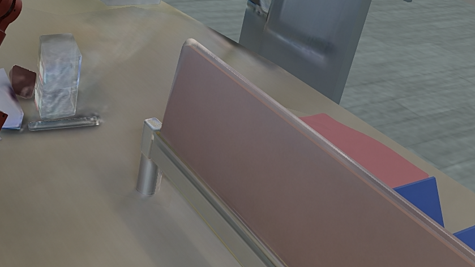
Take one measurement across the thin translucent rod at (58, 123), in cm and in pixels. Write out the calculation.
Real size ≈ 14.5 cm
Endpoints: (28, 126), (99, 120)
Size in the image = √((99 - 28)² + (126 - 120)²) = 71 px
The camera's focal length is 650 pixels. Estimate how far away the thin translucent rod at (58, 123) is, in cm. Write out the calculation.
Distance from the camera = focal length × real size / size in the image = 650 × 14.5 / 71 = 132.7 cm
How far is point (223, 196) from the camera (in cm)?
93.1
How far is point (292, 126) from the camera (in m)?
0.790
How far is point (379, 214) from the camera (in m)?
0.688
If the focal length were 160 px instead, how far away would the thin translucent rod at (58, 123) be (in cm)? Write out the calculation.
Distance from the camera = focal length × real size / size in the image = 160 × 14.5 / 71 = 32.7 cm
